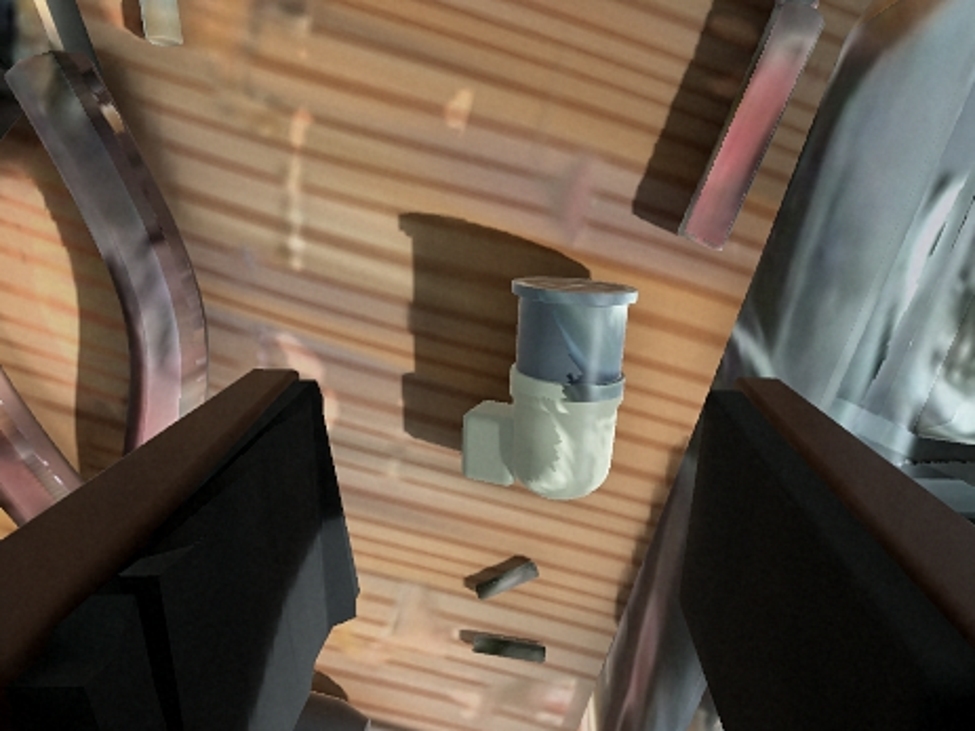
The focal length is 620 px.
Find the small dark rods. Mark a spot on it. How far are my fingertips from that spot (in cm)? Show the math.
Where the fingertips would meet: at (517, 499), depth ≈ 6.4 cm
Small dark rods: at (483, 643), depth ≈ 15.1 cm
Ahead = object depth - fingertip depth = 15.1 - 6.4 = 8.7 cm
Right of the fingertips ≈ -1.1 cm
Down from the fingertips ≈ 4.8 cm
Straight-line distance = sqrt(ahead^2 + right^2 + down^2) = sqrt(8.7^2 + (-1.1)^2 + 4.8^2) = 10.0 cm
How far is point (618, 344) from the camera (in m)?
0.12
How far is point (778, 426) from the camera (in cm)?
5.0
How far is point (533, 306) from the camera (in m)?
0.11
